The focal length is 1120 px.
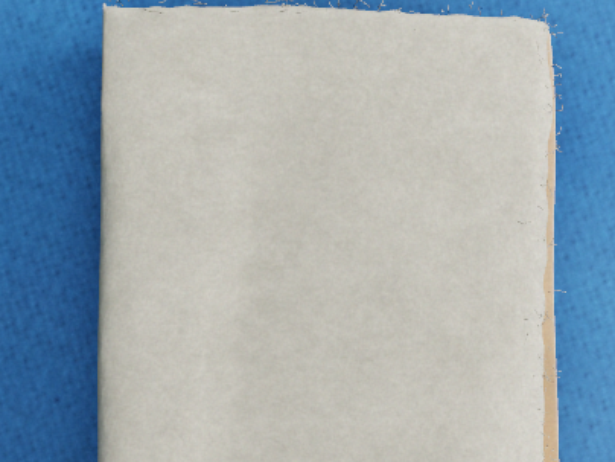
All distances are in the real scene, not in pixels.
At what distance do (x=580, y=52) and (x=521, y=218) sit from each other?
0.046 m

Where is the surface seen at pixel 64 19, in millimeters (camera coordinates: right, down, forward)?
(-38, -33, 173)

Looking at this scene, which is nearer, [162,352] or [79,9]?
[162,352]

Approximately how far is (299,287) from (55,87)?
0.059 m

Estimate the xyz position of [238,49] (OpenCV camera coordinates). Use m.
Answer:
(-0.009, -0.023, 0.140)

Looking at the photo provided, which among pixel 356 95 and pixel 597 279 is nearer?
pixel 356 95

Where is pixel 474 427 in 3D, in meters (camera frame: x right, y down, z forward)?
(0.021, 0.025, 0.142)

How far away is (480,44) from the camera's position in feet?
0.471

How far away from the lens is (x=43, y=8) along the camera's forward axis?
17.2 centimetres

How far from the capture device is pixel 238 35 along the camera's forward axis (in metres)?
0.140

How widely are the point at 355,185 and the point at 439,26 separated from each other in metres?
0.023

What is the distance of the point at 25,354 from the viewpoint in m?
0.173

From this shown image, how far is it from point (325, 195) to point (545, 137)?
29 millimetres

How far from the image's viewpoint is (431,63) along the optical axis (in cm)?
14.3

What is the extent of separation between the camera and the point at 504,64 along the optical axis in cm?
14.4

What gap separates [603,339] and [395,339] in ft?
0.170

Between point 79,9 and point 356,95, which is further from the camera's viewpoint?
point 79,9

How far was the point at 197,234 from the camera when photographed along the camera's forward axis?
5.41 inches

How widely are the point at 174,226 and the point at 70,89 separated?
0.047 m

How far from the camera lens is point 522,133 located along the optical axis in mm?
144

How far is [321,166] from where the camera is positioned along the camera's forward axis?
14.1 centimetres
